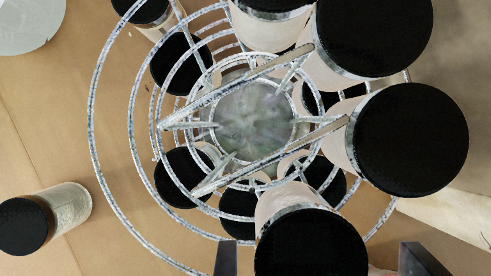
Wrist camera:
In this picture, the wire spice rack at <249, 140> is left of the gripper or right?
left

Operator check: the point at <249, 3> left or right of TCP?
left

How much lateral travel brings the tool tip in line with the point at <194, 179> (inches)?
2.5 in to the left

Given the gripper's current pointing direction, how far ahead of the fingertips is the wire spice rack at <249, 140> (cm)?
~22.2 cm

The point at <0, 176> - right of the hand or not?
no

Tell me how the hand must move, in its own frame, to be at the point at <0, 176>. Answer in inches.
10.4 in to the left; 1.1 in down; 9.1 in forward

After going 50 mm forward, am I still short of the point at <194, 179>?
yes

